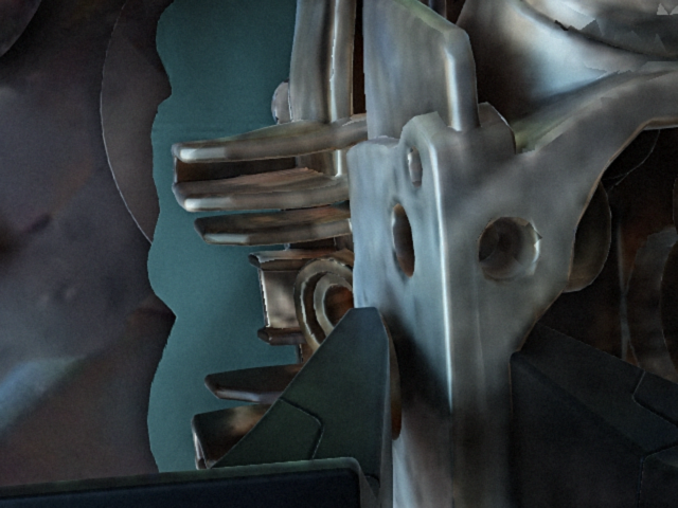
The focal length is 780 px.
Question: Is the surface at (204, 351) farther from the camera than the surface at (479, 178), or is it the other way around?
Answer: surface at (204, 351)

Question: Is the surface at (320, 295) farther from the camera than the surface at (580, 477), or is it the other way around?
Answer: surface at (320, 295)

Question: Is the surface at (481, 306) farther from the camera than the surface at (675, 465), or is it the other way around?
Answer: surface at (481, 306)

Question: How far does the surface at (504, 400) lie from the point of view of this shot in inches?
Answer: 3.4

